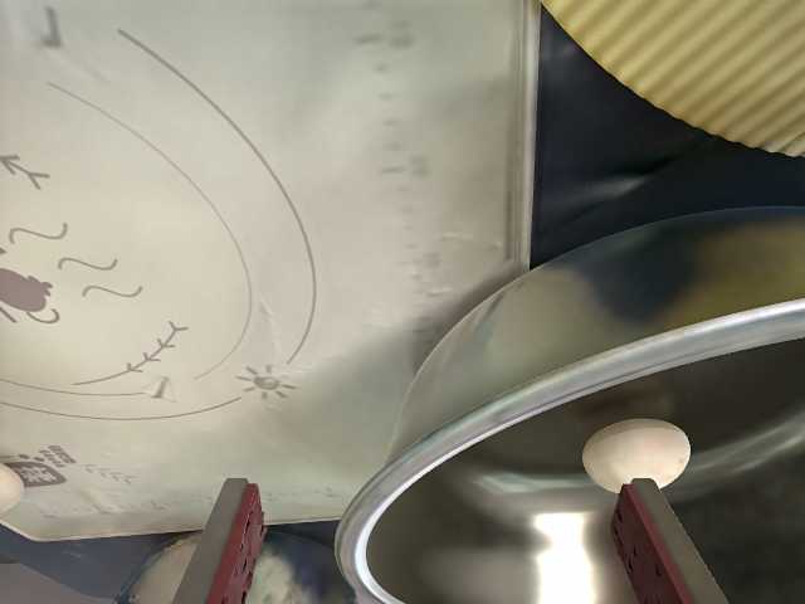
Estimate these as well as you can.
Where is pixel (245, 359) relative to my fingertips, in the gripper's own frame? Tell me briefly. Move 95 millimeters left, 59 millimeters down and 154 millimeters forward.
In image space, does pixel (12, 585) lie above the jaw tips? No.
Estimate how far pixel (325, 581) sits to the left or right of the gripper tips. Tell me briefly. Maybe 77 millimeters left.
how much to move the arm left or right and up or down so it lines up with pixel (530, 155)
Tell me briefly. Move 40 millimeters right and 60 millimeters up.
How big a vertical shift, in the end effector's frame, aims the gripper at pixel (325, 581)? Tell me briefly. Shift 328 millimeters down to line up.
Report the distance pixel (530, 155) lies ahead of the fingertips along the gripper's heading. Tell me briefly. Roughly 113 millimeters ahead of the tips.
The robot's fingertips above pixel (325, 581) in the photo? Yes.
